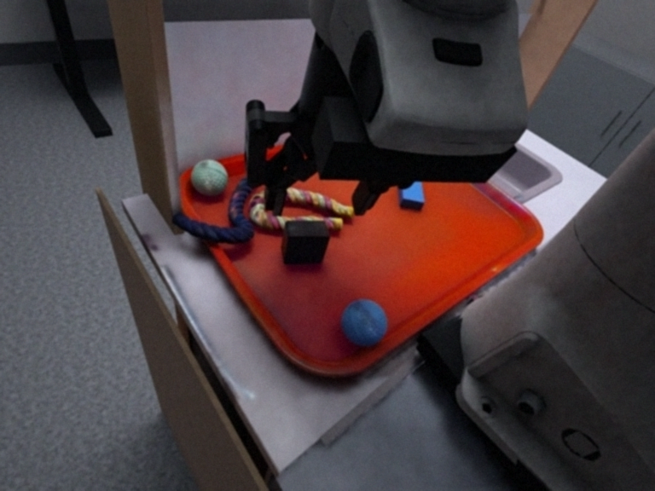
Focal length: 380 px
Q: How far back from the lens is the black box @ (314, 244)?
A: 376 mm.
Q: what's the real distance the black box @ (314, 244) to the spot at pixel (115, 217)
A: 229 mm.
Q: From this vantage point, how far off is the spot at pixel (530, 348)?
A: 262 mm.
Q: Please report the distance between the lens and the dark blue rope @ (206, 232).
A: 361 mm.
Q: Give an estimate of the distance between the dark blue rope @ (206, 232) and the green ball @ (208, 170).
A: 86 mm.
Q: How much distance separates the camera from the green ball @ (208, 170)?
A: 411 mm.
